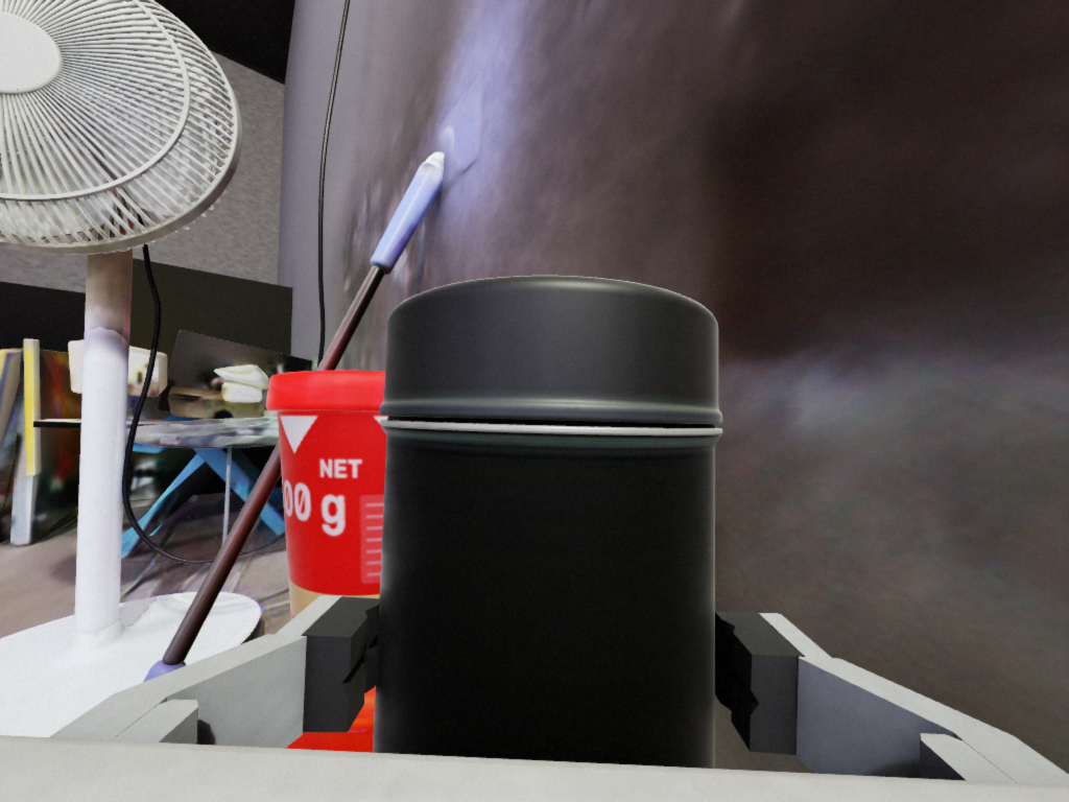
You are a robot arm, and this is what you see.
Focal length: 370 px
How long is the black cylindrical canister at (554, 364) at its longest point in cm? 6.5 cm
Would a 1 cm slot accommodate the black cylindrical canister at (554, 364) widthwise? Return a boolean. False
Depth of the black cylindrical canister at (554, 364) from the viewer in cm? 5.8 cm
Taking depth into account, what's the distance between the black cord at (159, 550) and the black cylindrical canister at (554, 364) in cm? 68.7 cm
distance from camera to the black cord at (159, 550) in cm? 48.6 cm
